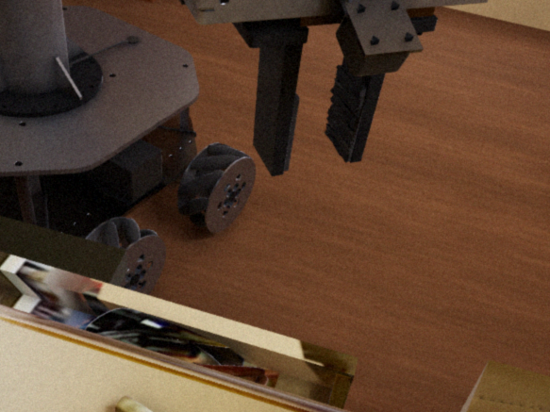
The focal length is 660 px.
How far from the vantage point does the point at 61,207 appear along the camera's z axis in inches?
48.97

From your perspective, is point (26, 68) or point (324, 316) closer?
point (26, 68)

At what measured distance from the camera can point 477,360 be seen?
50.29 inches

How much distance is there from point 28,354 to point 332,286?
1.07 meters

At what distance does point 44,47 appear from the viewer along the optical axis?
45.98 inches

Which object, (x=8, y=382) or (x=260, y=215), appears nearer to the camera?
(x=8, y=382)

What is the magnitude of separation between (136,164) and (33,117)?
0.20 meters

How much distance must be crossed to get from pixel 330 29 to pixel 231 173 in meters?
1.06

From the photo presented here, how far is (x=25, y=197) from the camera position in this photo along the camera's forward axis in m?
1.12

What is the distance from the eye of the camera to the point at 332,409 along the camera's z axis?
0.34 m

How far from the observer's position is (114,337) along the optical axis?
1.726 feet

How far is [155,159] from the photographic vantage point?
1.27 metres

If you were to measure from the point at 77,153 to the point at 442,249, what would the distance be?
32.56 inches

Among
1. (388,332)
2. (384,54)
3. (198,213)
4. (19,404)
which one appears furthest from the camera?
(198,213)

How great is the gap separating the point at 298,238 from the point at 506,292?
46.3 centimetres

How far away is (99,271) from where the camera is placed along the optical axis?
0.81 m

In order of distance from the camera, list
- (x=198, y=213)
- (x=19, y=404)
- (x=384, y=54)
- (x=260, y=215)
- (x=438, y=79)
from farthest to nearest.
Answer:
(x=438, y=79)
(x=260, y=215)
(x=198, y=213)
(x=19, y=404)
(x=384, y=54)

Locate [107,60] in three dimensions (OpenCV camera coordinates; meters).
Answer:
(-0.338, -0.293, 1.344)

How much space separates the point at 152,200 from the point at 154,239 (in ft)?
1.08

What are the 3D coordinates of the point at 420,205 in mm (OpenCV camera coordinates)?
(353, -2, 1603)

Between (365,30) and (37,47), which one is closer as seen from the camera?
(365,30)

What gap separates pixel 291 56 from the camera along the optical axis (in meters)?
0.30

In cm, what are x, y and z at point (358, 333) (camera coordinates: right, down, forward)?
(16.5, 25.0, 129.7)
